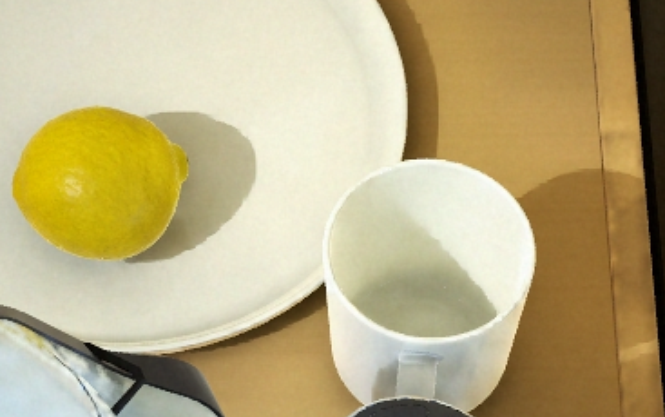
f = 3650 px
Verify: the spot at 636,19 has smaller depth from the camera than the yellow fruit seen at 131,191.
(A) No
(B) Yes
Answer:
A
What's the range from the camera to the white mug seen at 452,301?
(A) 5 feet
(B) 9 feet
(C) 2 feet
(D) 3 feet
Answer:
A
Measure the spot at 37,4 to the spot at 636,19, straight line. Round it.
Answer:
3 feet
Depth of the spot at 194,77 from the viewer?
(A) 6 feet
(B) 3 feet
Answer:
A
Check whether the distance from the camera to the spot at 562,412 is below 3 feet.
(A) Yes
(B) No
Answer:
B
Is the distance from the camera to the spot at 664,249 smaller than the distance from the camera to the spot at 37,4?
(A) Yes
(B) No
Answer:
B
